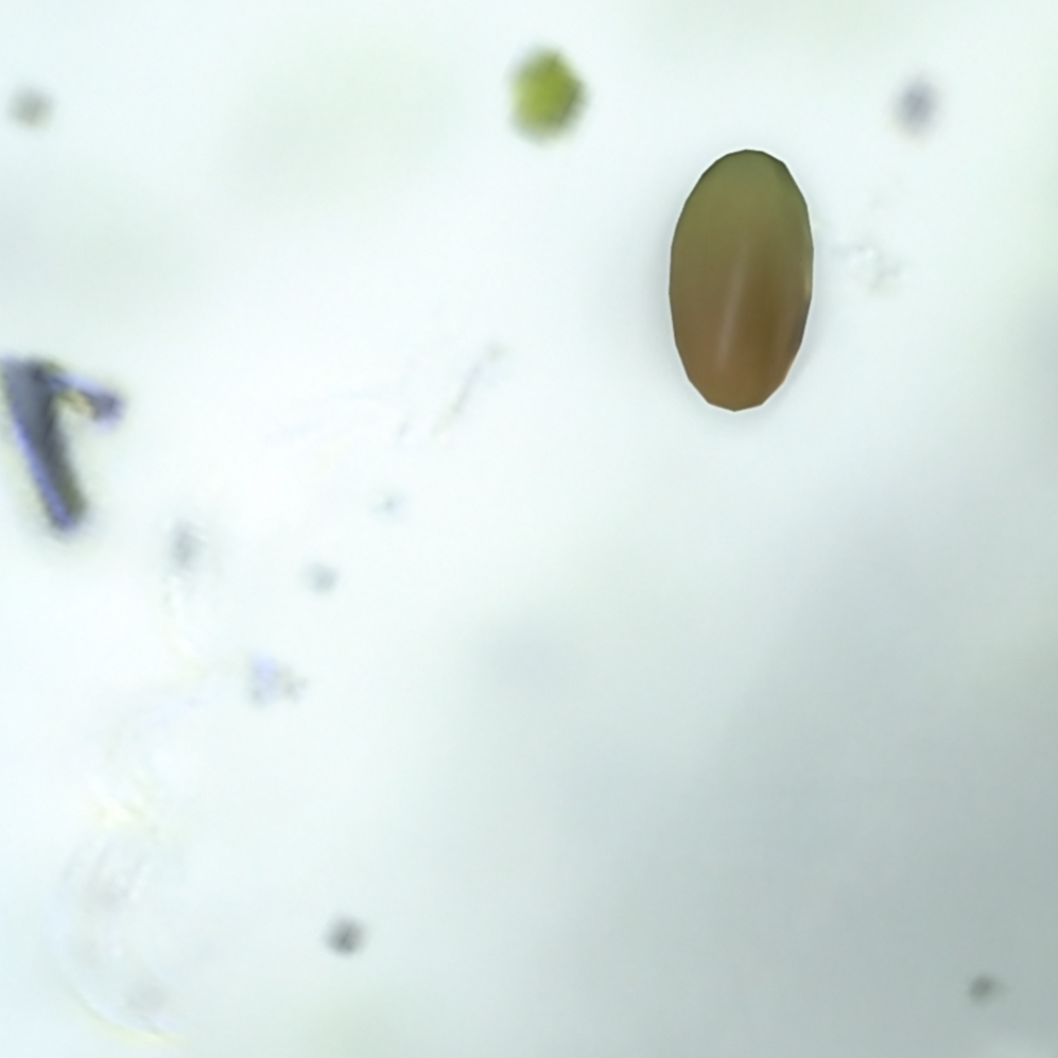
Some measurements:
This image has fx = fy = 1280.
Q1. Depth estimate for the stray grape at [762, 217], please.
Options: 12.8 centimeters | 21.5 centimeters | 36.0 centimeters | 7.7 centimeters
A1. 12.8 centimeters

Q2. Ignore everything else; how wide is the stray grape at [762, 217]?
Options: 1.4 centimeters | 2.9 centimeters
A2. 1.4 centimeters

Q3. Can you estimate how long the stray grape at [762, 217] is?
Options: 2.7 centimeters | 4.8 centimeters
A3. 2.7 centimeters

